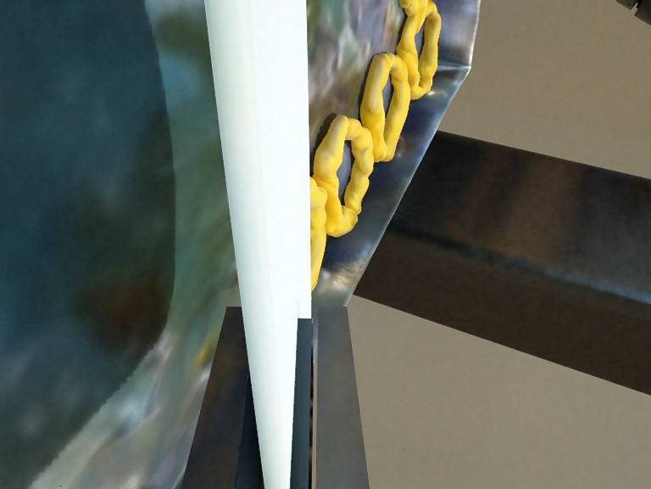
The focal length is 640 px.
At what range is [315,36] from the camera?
235 millimetres

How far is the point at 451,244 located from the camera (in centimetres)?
54.2

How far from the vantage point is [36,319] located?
146 millimetres

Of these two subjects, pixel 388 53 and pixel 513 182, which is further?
pixel 513 182

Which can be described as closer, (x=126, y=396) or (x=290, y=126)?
(x=290, y=126)

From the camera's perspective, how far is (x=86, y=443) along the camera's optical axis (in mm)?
177

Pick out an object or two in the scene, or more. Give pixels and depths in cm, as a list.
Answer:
- white dough scraper (279, 102): 5.3 cm
- dough ring (364, 166): 30.5 cm

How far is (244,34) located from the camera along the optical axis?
3.2 centimetres

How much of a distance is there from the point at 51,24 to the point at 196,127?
59 millimetres

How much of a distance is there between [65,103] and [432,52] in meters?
0.259

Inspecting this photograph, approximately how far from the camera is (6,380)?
14.3 cm

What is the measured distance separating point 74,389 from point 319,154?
0.442 ft

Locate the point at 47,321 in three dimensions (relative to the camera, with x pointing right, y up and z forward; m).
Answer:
(-0.066, -0.018, 0.150)

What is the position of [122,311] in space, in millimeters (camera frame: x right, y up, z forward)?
(-56, -18, 175)

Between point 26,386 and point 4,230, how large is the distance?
1.62 inches

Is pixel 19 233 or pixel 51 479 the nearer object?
pixel 19 233

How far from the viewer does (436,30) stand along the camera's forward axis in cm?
35.1

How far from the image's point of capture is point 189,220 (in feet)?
0.632
